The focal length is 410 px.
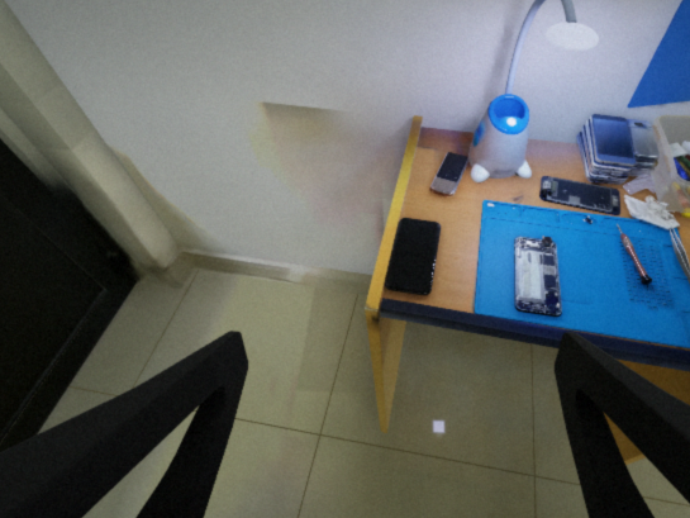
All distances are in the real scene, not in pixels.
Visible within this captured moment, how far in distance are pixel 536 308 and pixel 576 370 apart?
0.51m

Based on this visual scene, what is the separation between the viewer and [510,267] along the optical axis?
598mm

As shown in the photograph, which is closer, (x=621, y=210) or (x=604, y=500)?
(x=604, y=500)

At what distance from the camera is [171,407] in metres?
0.09

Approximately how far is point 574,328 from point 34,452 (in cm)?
59.2

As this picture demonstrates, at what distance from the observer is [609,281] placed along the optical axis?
564 mm

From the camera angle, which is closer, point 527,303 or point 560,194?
point 527,303

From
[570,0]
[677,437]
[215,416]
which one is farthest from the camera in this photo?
[570,0]

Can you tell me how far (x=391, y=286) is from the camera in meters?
0.59

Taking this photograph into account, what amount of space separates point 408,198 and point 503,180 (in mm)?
181

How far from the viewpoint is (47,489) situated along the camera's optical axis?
62 millimetres

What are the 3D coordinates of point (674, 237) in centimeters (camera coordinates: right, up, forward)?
(54.0, 3.6, 59.8)

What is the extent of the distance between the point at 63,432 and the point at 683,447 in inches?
3.93

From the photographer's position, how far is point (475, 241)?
2.092ft

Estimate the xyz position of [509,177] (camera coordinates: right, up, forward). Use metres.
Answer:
(0.307, 0.151, 0.712)

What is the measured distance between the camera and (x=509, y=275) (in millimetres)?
590

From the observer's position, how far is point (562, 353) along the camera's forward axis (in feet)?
0.34
